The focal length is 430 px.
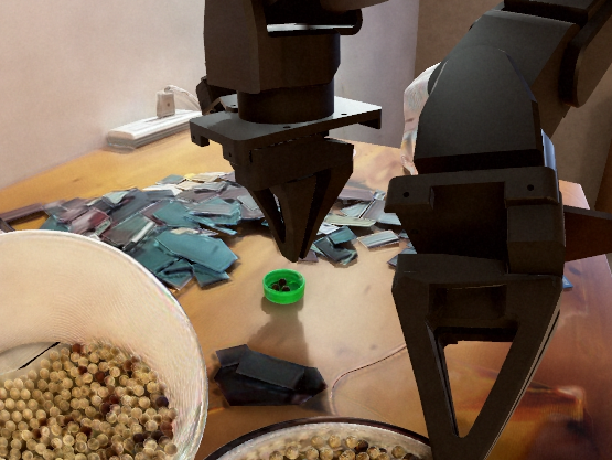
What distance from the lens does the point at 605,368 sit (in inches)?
8.68

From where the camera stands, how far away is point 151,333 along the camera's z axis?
0.173 meters

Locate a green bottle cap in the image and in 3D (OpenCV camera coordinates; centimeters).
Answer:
[293,296], at (-0.8, 4.5, 28.8)

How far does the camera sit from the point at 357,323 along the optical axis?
27.4 cm

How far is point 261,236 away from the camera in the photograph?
0.378 metres

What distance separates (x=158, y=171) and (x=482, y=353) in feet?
1.448

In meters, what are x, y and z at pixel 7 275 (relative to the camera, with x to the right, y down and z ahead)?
(-0.126, 0.020, 0.149)

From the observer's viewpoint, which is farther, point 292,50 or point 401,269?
point 292,50

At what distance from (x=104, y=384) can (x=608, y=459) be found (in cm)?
26.0

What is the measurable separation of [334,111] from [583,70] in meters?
0.149

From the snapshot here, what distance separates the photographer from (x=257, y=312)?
28.2 centimetres

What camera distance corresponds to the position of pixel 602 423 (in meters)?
0.184

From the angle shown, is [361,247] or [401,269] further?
[361,247]

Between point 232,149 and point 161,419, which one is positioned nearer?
point 161,419

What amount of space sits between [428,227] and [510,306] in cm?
4.9

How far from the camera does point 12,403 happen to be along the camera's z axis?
0.152 meters

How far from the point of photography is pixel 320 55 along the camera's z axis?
20.1 cm

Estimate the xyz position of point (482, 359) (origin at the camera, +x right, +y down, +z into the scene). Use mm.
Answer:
(109, 81, 240)
